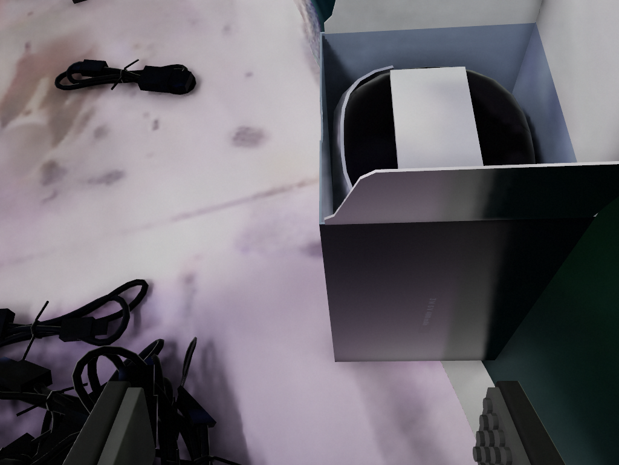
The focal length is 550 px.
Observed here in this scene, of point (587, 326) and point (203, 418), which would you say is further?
point (587, 326)

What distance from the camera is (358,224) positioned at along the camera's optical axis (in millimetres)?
139

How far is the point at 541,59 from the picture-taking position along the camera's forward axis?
167 mm

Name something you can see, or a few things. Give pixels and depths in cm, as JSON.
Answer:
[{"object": "black cord", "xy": [168, 76], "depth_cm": 32.0}]

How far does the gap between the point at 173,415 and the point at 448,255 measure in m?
0.124

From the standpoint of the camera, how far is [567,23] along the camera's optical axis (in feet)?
0.478

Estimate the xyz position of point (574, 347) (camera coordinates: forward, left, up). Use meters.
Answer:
(0.234, -0.113, -0.049)

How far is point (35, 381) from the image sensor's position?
225 mm

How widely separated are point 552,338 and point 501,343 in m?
0.038

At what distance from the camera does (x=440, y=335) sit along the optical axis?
0.670 ft

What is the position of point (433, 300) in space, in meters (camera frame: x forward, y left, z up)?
(0.176, -0.040, -0.022)

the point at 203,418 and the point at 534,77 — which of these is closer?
the point at 534,77

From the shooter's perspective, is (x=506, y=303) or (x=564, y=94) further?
(x=506, y=303)

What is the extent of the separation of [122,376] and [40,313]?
0.082 meters

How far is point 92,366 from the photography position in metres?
0.199

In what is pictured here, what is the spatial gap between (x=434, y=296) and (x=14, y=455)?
17.2 cm

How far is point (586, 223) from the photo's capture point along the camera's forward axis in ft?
0.449

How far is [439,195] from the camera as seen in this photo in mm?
119
